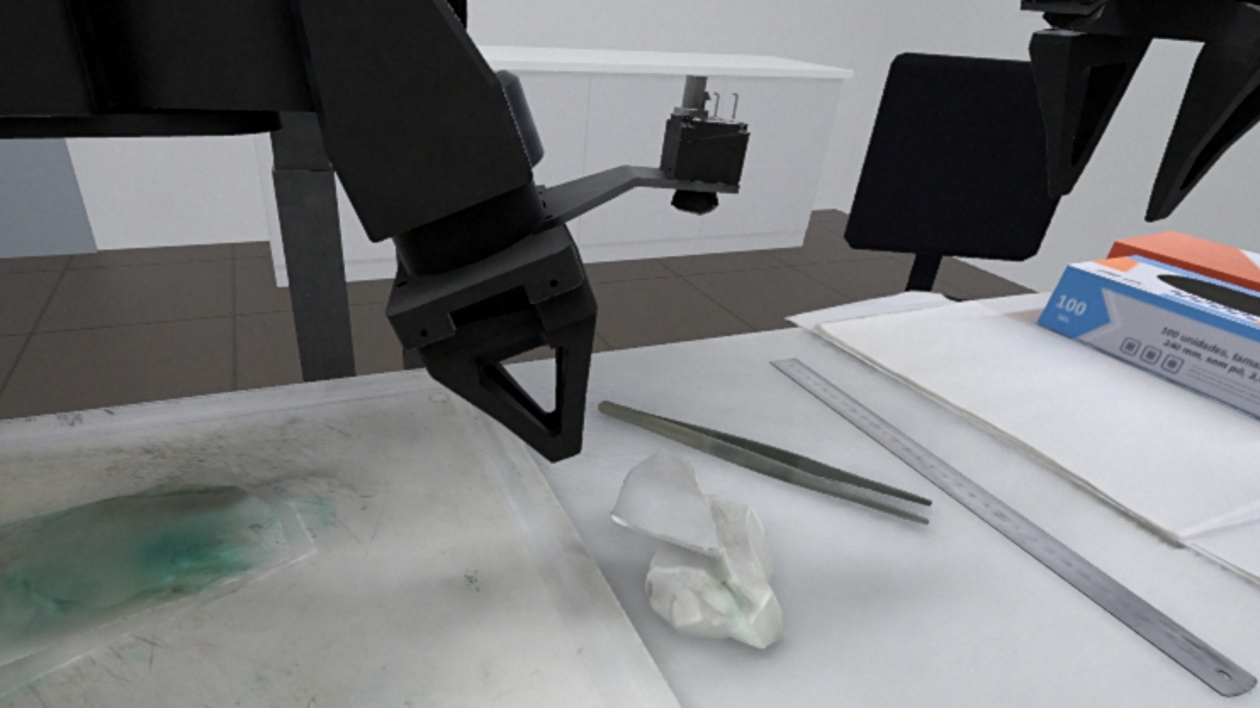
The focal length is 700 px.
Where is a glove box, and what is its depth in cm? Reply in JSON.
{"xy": [1238, 355], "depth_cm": 51.5}
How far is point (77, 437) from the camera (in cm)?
39.8
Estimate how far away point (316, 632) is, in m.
0.291
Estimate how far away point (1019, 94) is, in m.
1.363
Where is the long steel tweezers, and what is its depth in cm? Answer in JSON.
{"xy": [795, 472], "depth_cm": 40.7}
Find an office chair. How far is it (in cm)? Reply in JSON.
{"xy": [945, 185], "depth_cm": 145.9}
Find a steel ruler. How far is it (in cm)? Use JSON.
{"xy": [1133, 606], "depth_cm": 34.1}
